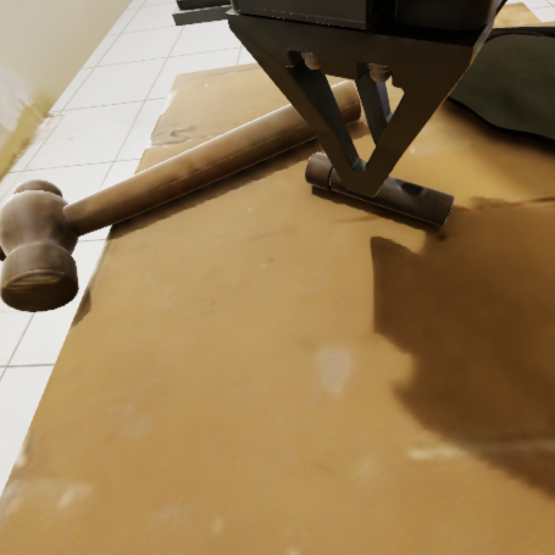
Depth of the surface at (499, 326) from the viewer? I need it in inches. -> Depth: 4.9 inches.
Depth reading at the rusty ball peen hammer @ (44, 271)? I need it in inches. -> Depth: 6.3 inches.
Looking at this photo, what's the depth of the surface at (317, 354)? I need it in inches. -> Approximately 5.3 inches.
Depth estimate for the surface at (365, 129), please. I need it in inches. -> Looks like 7.9 inches.
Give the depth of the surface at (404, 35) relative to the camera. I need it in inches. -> 2.7 inches from the camera.
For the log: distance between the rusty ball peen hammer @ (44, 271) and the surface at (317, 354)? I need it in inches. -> That's roughly 4.8 inches.
